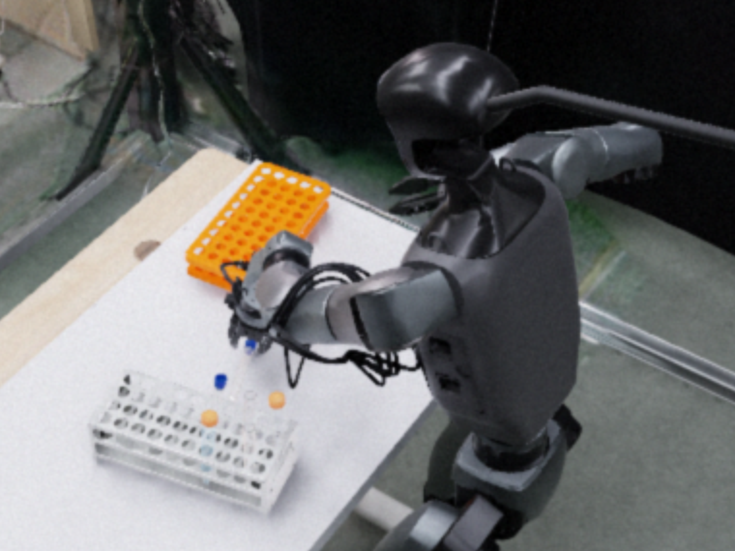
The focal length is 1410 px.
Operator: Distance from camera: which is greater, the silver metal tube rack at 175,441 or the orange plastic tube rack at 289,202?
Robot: Looks like the orange plastic tube rack.
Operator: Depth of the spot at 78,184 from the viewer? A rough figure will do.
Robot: 3.1 m, roughly.
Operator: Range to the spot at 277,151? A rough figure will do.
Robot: 3.2 m.
